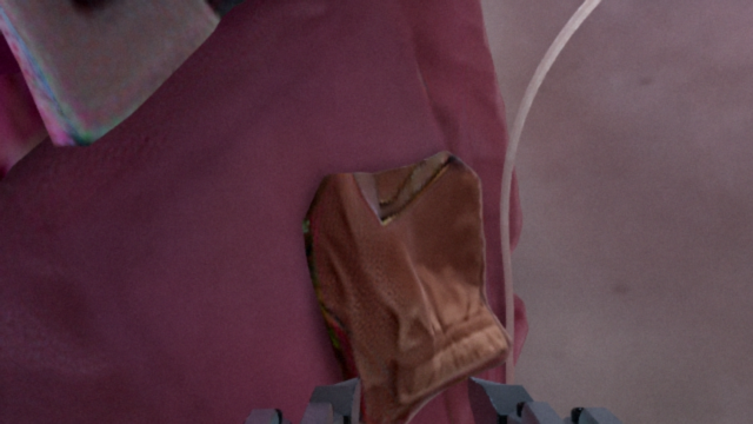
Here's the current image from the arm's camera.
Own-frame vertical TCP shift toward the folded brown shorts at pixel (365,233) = Up.
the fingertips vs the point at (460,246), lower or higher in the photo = Lower.
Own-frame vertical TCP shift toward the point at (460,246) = Up.
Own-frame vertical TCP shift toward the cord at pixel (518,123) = Up.
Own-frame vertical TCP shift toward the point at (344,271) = Up.
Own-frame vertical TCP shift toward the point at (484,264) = Up.
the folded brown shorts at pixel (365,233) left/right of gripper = Left.
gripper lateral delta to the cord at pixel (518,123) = 73 millimeters right.
